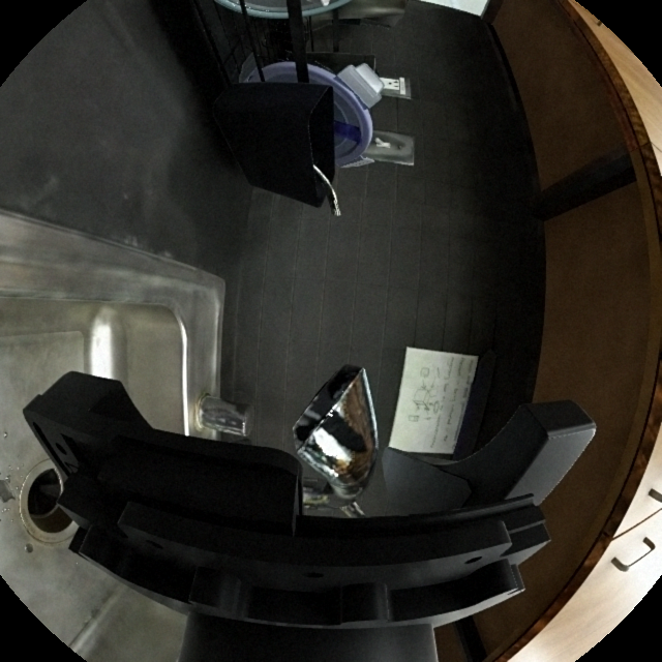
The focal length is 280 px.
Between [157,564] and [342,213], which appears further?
[342,213]

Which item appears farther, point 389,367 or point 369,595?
point 389,367

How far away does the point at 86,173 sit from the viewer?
0.371 feet

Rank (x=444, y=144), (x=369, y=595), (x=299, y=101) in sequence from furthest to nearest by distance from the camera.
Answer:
(x=444, y=144) > (x=299, y=101) > (x=369, y=595)

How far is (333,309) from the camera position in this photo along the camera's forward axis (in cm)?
43.4

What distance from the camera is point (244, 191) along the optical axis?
395mm

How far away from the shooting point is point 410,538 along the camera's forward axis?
0.025 meters

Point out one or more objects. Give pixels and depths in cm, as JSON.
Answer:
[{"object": "faucet spout", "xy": [348, 433], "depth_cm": 13.2}]

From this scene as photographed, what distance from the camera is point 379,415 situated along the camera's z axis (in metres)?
0.441

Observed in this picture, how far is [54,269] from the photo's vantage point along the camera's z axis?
0.348ft

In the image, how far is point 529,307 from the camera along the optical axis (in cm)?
41.8

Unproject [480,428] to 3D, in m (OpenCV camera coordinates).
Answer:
(0.266, 0.174, 0.435)

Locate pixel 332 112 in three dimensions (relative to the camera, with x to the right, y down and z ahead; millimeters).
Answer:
(1, -201, 207)

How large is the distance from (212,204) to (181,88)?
0.495ft

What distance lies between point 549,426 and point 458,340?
1.379 feet

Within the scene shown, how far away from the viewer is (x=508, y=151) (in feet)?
1.312

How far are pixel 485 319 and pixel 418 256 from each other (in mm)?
155

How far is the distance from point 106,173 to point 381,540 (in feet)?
0.767
